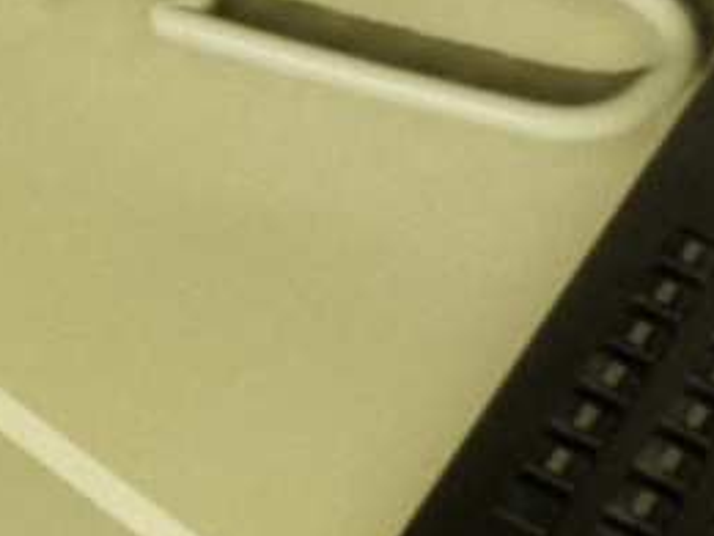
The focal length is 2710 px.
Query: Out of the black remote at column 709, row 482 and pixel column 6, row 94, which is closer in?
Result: The black remote at column 709, row 482.
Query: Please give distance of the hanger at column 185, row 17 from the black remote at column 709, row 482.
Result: 4.7 inches.
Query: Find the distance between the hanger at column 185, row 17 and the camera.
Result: 16.5 inches.
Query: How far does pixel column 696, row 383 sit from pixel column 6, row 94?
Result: 4.8 inches.
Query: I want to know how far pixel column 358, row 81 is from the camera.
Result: 16.3 inches.
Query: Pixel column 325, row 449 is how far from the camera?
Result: 15.1 inches.
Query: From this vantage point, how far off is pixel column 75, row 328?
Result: 15.5 inches.
